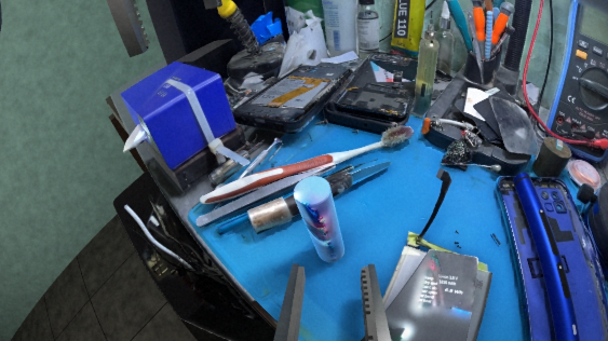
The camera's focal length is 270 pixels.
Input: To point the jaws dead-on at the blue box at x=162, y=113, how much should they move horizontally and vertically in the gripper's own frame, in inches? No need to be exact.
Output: left 5 and up 3
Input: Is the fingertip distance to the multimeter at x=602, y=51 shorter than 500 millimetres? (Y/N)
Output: Y
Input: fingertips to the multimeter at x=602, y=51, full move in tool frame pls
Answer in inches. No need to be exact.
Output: right 11, up 6 and forward 3
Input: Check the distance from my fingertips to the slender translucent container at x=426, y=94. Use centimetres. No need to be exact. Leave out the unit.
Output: 20
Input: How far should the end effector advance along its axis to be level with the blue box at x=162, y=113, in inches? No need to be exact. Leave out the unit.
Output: 3
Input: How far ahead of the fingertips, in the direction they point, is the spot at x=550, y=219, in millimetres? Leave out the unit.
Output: 32
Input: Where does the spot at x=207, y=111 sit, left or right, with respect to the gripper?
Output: left
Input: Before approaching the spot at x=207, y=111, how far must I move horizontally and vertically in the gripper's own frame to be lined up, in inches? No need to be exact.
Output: left 4 and up 3
